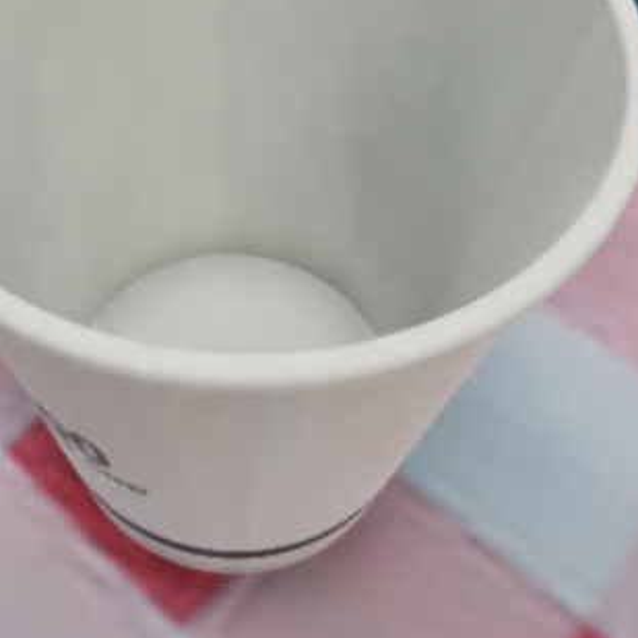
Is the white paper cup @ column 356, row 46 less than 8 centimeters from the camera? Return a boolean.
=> false
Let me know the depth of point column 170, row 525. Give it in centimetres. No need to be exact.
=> 12 centimeters
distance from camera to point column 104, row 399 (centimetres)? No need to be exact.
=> 8 centimeters
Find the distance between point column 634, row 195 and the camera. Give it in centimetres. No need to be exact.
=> 19 centimeters
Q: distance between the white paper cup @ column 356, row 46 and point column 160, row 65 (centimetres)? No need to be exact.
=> 3 centimeters
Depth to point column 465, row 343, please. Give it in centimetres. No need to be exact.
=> 7 centimeters
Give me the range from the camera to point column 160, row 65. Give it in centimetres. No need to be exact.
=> 13 centimeters
